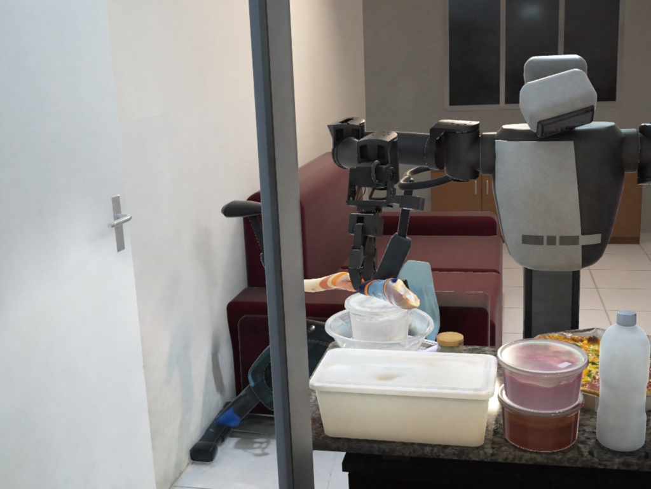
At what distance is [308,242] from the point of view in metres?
3.75

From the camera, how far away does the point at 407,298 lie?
1707 mm

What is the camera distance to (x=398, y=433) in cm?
147.6

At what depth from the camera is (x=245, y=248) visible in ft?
12.27

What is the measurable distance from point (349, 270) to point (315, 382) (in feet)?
1.15

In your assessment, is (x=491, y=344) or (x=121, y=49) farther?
(x=491, y=344)

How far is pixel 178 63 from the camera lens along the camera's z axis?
3.01 meters

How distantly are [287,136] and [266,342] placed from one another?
7.317ft

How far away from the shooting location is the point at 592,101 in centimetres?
176.2

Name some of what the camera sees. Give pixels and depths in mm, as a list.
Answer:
- translucent white plastic bottle (623, 379): 1368 mm

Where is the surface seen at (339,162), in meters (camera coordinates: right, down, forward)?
(0.036, -0.206, 2.028)

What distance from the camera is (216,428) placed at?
3.31 metres

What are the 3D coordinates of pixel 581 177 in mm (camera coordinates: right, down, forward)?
(590, -155, 1852)

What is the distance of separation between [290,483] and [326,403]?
177mm

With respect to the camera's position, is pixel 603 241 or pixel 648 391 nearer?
pixel 648 391

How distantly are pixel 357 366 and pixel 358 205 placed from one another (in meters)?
0.41

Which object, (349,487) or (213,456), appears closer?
(349,487)

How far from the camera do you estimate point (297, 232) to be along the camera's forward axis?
1368 mm
